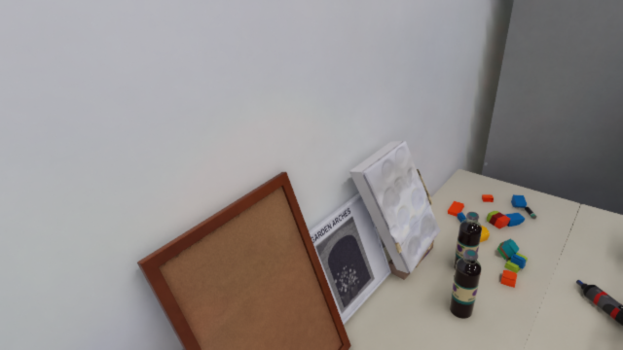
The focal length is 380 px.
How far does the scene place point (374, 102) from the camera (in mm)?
886

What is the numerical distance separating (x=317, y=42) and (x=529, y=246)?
0.83 meters

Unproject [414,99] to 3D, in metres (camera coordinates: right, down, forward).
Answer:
(0.280, -0.206, 1.031)

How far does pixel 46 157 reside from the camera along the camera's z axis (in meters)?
0.42

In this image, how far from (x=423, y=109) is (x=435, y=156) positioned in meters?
0.23

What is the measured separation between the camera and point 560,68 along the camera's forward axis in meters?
1.17

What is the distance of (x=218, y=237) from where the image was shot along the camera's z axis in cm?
60.5

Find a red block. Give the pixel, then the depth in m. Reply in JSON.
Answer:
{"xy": [498, 223], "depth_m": 1.125}

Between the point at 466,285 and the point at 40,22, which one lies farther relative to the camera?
the point at 466,285

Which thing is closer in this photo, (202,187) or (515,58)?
(202,187)

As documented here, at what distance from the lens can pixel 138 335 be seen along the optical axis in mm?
581

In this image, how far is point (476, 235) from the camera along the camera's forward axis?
0.92 metres

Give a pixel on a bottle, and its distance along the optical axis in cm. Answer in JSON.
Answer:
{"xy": [463, 306], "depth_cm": 84.8}

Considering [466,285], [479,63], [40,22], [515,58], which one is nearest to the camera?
[40,22]

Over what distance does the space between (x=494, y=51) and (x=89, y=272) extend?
1.44m

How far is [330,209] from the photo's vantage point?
2.886 ft

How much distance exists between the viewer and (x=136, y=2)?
1.450 ft

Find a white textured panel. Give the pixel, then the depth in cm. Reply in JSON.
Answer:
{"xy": [391, 179], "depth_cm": 87.4}

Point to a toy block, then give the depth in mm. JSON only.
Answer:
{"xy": [515, 260], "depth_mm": 983}

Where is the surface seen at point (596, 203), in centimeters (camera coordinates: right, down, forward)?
(98.7, 10.0, 130.8)

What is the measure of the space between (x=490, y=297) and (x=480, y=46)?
82.6cm

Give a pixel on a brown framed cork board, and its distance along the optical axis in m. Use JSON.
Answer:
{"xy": [259, 249], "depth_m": 0.662}
